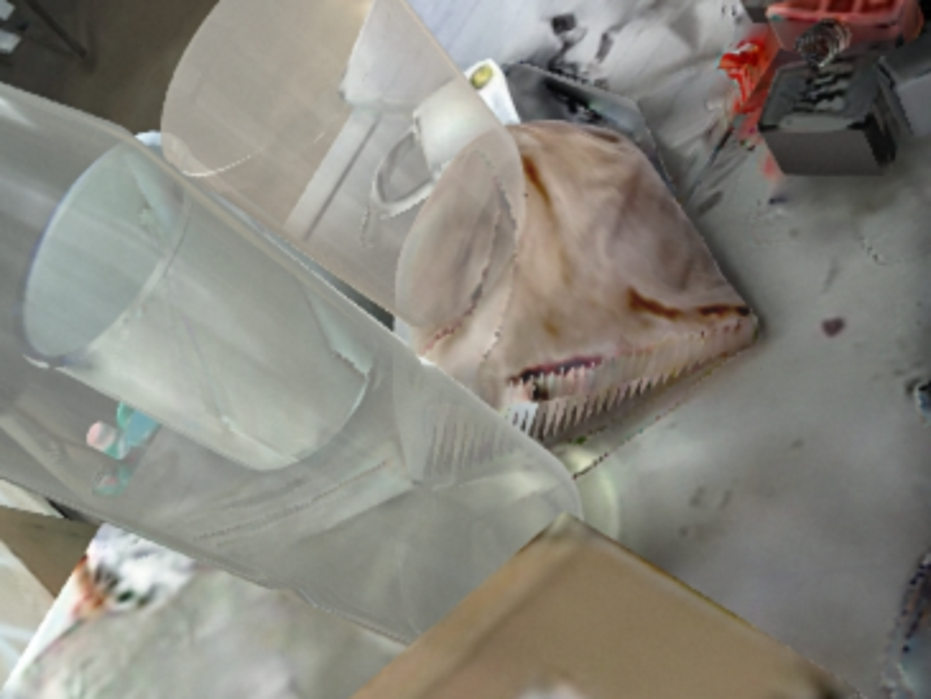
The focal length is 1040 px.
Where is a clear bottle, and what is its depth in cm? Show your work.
Position in the image: (187, 406)
Opposite edges: (31, 492), (168, 161)
Size in pixels = √((168 - 31)² + (492 - 161)²) = 358 px
True size ≈ 6.2 cm
Depth = focal length · true size / size in pixels = 1040 · 6.2 / 358 = 18.0 cm
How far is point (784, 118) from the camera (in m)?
0.265
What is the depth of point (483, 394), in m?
0.280
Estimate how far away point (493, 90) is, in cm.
34.7
